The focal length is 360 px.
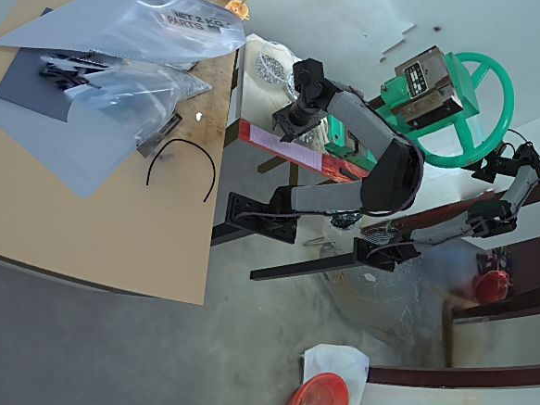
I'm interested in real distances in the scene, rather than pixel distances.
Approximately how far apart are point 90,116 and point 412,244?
3.080 feet

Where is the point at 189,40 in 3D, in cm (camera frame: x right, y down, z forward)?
(-18.7, -37.7, 76.0)

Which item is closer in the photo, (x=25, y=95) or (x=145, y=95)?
(x=25, y=95)

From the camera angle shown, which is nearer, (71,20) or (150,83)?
(71,20)

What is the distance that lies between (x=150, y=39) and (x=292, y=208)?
496mm

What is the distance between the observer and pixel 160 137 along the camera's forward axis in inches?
29.85

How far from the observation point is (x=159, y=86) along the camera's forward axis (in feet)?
2.539

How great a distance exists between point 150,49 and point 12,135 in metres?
0.353

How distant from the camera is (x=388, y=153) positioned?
0.567 m

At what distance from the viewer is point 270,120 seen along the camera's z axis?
1.010 meters

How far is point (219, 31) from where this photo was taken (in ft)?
2.647

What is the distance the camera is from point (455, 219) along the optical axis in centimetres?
95.5

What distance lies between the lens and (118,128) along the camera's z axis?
692 millimetres

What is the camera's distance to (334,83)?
27.07 inches

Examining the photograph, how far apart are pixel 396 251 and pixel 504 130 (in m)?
0.508

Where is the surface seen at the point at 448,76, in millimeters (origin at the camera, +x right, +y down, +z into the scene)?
(502, -340, 867)

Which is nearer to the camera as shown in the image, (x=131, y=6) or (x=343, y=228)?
(x=131, y=6)
